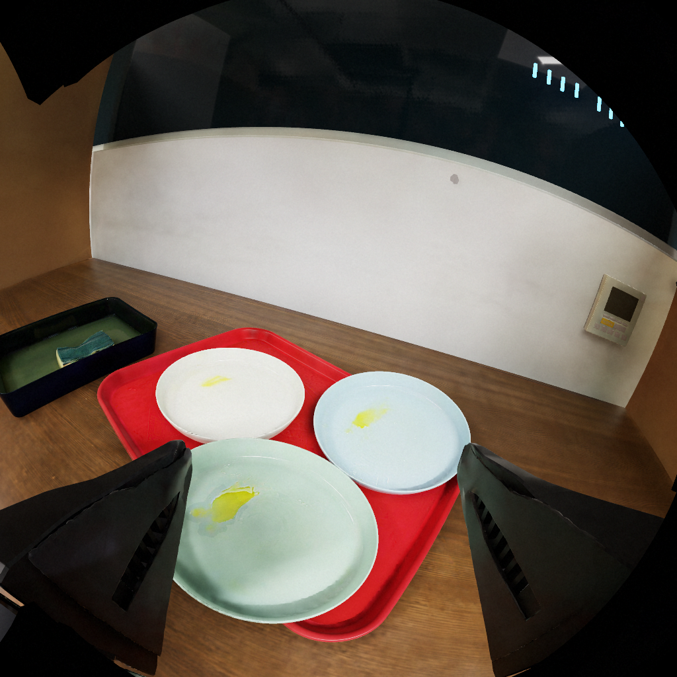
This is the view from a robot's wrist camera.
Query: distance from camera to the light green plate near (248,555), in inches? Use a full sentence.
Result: The camera is separated from the light green plate near (248,555) by 8 in.
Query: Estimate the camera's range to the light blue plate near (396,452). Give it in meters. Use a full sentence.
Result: The camera sees the light blue plate near (396,452) at a depth of 0.33 m.
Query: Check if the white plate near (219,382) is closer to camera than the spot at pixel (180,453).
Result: no
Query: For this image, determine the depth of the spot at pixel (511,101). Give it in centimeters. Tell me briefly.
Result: The spot at pixel (511,101) sits 41 cm from the camera.
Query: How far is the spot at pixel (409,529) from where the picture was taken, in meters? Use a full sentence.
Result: From the lens, the spot at pixel (409,529) is about 0.25 m away.
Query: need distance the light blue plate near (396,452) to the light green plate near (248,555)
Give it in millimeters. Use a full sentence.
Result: In the real scene, the light blue plate near (396,452) and the light green plate near (248,555) are separated by 195 mm, point to point.
